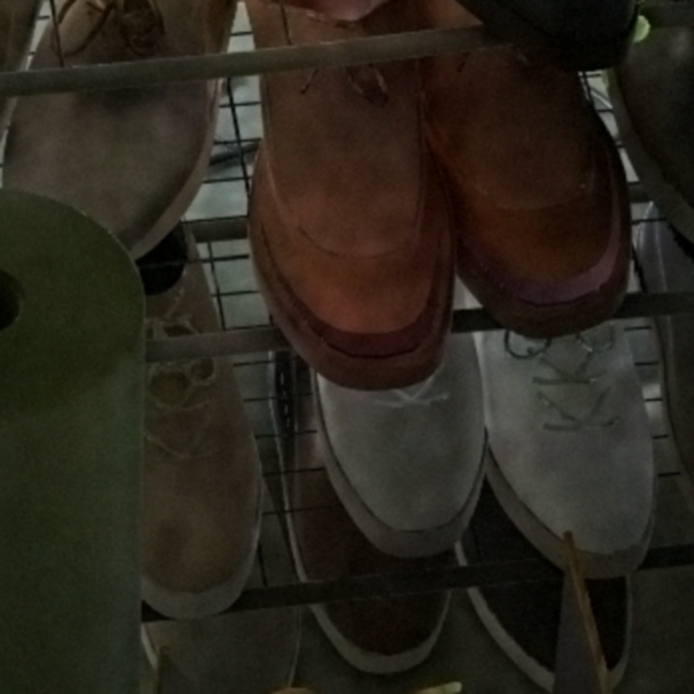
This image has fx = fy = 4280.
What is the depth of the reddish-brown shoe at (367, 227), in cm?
220.2
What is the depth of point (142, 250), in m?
2.19
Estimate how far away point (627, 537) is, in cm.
231.7
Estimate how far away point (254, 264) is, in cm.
219.2
